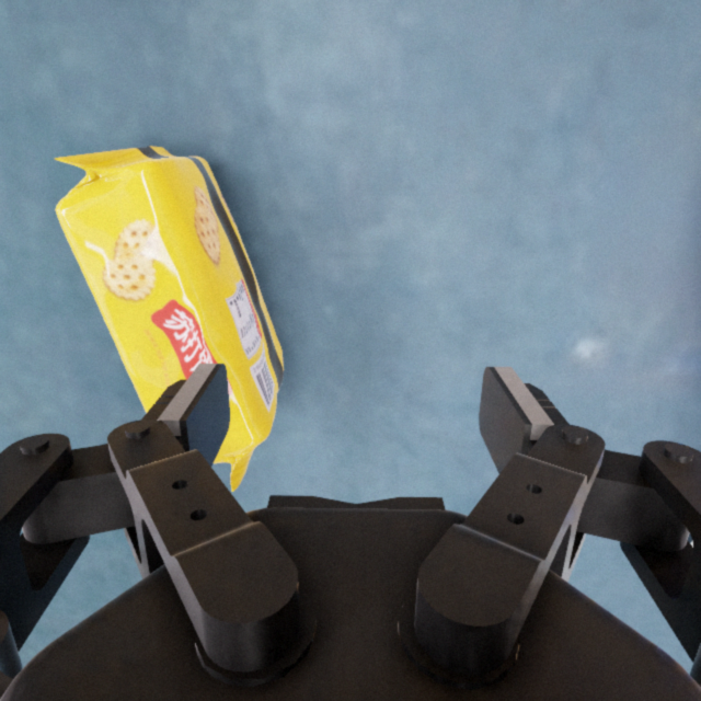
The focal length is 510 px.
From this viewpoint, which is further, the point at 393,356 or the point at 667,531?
the point at 393,356

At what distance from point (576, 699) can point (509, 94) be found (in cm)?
26.1

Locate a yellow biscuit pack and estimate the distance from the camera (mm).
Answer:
(119, 228), 193 mm

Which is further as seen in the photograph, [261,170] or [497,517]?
[261,170]

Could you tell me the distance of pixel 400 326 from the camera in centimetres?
29.8

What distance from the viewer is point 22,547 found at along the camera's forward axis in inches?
4.07

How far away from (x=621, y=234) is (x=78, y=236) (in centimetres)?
26.1

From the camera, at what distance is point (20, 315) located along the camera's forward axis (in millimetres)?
308

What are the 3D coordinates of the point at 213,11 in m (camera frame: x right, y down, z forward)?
(-0.066, -0.163, 0.246)

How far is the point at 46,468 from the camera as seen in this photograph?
3.76 inches

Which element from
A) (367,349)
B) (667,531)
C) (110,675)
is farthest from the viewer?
(367,349)

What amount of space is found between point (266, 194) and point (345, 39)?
0.275 ft

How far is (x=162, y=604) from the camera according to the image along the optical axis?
0.068 m

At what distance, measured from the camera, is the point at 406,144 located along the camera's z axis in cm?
26.2

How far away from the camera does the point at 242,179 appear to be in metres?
0.273

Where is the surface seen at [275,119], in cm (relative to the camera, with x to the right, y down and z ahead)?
(-3.8, -11.8, 26.2)

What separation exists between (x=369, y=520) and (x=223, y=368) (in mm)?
79

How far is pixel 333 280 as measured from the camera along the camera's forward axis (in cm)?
29.0
